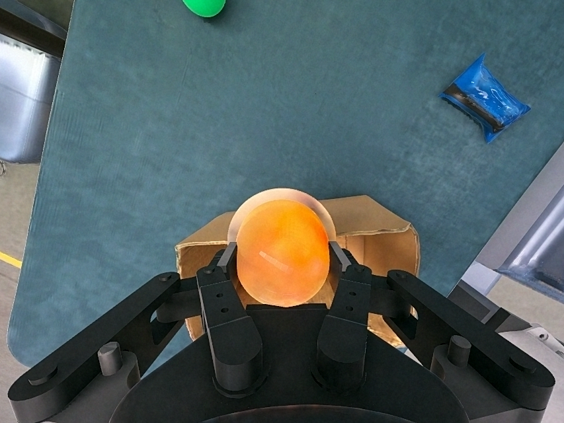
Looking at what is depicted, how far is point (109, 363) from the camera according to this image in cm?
6.5

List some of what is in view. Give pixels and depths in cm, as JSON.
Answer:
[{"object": "orange jelly cup", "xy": [271, 248], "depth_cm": 12.5}]

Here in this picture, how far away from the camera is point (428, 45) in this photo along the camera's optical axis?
30.3cm

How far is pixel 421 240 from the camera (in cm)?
36.8

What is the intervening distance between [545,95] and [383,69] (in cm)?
22.9

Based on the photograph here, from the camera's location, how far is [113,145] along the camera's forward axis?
1.180 ft

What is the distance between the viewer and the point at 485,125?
1.004ft

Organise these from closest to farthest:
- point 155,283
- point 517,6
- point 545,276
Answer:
point 155,283 → point 517,6 → point 545,276

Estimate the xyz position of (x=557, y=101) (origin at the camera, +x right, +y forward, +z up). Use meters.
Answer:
(0.387, 0.309, 0.154)

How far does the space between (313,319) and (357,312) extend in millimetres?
15

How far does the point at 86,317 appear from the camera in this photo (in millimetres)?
442

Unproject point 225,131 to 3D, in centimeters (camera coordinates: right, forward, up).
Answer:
(-8.5, 34.5, 12.2)

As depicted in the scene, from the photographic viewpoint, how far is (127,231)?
0.39 metres

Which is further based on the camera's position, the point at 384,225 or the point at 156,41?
the point at 156,41

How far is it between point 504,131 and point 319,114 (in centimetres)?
27.0

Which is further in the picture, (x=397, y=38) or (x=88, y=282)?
(x=88, y=282)

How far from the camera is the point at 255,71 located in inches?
12.71

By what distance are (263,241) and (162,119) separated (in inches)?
12.53
